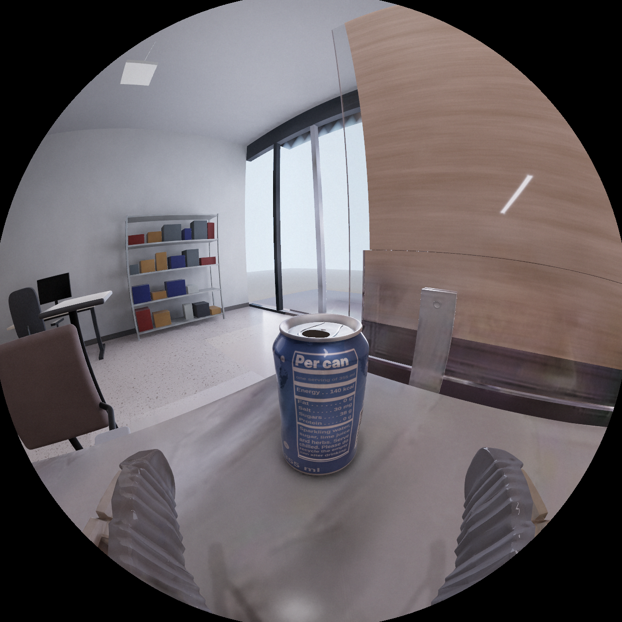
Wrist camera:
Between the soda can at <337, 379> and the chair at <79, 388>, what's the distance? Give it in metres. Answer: 0.772 metres.
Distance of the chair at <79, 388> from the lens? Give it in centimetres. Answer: 36.0 centimetres.
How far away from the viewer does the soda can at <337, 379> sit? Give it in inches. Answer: 4.7 inches.
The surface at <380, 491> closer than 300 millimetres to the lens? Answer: Yes.
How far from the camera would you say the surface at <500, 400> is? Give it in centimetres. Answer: 50.0 centimetres.
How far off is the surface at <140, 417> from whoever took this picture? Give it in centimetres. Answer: 115.2 centimetres.
